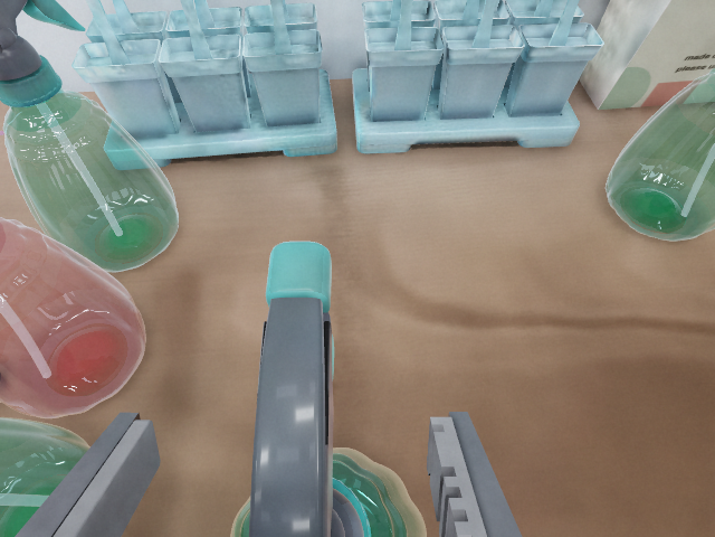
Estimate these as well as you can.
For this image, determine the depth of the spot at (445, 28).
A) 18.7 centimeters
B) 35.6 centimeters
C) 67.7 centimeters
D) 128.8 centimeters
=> B) 35.6 centimeters
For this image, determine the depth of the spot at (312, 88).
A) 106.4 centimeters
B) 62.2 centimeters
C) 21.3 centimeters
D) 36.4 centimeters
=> D) 36.4 centimeters
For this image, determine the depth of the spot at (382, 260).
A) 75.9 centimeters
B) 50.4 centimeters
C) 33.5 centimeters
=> C) 33.5 centimeters
